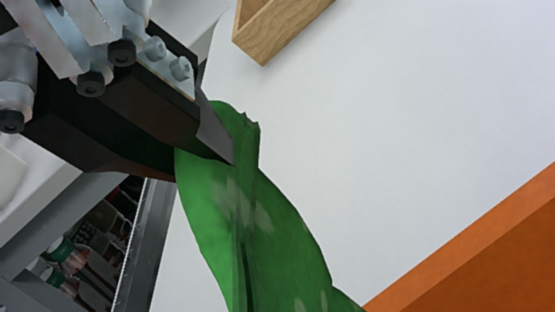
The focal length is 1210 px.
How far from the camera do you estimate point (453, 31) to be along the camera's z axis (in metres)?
0.841

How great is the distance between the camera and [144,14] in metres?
0.260

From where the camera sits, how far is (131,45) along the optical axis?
0.255m

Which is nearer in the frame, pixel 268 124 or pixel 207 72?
pixel 268 124

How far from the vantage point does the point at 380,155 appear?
31.82 inches

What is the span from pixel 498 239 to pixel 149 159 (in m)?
0.238

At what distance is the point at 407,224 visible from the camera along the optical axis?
0.722 m

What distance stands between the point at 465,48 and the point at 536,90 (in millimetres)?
115

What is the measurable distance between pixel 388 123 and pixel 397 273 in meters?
0.162

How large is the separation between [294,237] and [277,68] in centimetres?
72.5

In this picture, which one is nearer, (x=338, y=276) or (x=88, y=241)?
(x=338, y=276)

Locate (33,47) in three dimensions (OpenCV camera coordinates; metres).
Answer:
(-0.057, -0.026, 0.284)

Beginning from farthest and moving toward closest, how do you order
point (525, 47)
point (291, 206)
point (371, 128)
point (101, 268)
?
point (101, 268) > point (371, 128) > point (525, 47) > point (291, 206)

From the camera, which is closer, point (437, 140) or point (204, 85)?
point (437, 140)

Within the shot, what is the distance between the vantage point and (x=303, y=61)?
103.5 centimetres

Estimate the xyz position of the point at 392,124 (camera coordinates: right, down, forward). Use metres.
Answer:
(0.078, -0.022, 0.824)

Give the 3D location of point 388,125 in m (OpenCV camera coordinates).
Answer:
(0.076, -0.021, 0.827)

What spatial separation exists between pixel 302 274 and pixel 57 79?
105mm

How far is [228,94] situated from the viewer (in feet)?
3.728

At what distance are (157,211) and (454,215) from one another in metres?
1.518

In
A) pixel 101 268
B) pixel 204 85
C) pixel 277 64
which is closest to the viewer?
pixel 277 64

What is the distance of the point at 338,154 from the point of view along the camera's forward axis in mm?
861

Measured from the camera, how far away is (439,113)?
78.1 cm
